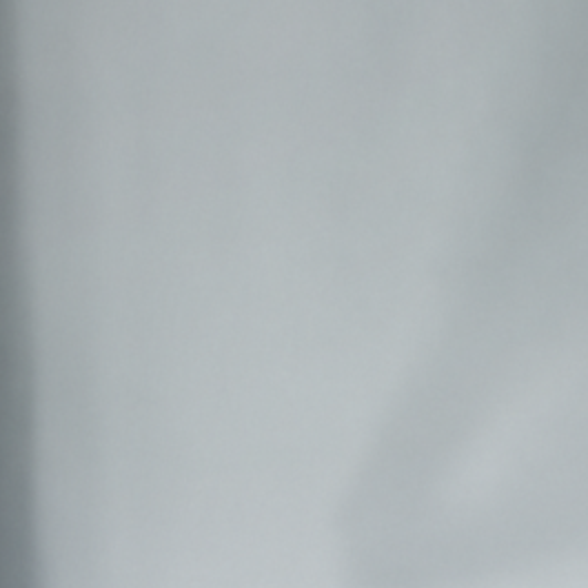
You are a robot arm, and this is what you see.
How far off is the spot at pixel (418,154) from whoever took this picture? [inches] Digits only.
5
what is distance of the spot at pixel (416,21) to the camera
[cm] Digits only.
12
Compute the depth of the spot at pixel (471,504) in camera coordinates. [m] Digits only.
0.14
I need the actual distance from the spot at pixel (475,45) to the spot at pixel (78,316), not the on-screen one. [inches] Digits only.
2
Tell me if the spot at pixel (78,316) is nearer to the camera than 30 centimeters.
yes
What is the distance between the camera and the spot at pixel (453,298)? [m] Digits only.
0.13
